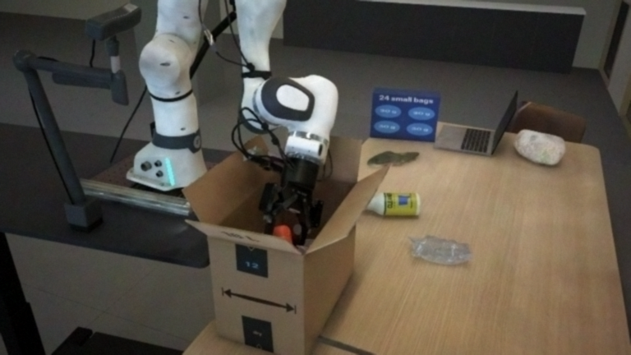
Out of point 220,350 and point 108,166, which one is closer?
point 220,350

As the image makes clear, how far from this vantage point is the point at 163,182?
1.33 m

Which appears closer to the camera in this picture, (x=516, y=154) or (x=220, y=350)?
(x=220, y=350)

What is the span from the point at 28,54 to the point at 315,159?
2.005ft

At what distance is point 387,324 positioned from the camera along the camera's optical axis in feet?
3.71

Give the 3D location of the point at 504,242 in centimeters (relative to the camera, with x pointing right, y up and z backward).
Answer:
(55.1, -18.8, -144.1)

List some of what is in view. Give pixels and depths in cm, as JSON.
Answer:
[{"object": "laptop", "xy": [471, 139], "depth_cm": 211.9}, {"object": "blue package", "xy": [398, 119], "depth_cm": 209.8}]

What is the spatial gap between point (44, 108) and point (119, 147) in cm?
65.4

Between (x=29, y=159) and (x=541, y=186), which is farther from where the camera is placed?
(x=541, y=186)

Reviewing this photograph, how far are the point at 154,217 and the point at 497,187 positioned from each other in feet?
3.80

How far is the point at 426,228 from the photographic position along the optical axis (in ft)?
4.93

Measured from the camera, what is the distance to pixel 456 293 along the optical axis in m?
1.23

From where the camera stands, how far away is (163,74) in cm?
113.3

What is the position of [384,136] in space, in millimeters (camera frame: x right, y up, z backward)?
(297, 176, -2142)

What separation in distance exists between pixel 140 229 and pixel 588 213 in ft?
4.49

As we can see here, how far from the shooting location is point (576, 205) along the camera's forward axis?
5.384 feet

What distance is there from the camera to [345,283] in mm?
1247

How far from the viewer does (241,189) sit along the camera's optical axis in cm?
110.6
